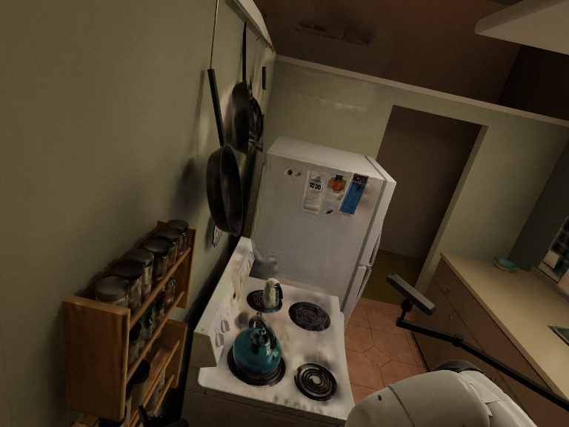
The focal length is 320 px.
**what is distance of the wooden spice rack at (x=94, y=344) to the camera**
0.50 m.

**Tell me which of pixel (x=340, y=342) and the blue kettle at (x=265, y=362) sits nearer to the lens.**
The blue kettle at (x=265, y=362).

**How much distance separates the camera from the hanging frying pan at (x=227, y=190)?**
1.06 m.

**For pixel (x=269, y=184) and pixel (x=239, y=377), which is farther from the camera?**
Pixel (x=269, y=184).

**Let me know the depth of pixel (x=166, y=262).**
0.64 m.

